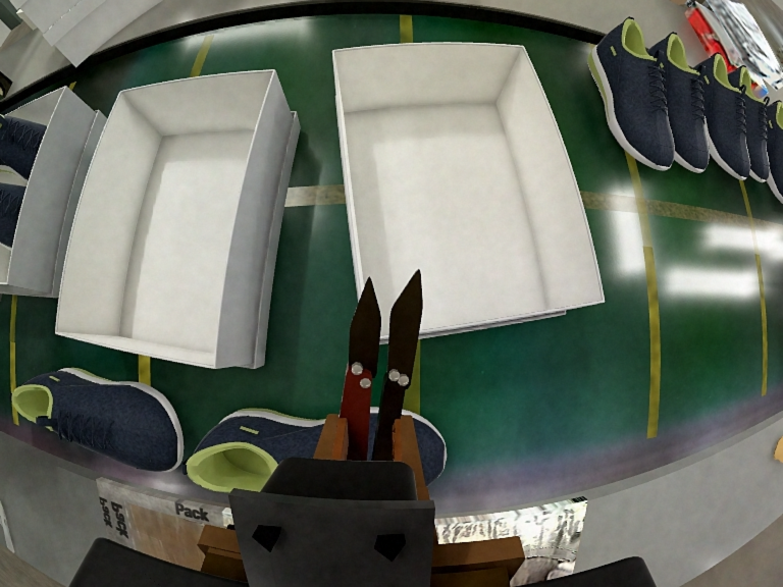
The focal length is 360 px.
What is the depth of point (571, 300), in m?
0.348
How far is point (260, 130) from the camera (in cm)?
31.2
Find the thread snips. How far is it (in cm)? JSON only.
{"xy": [357, 401], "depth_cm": 12.5}
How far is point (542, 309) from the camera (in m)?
0.408
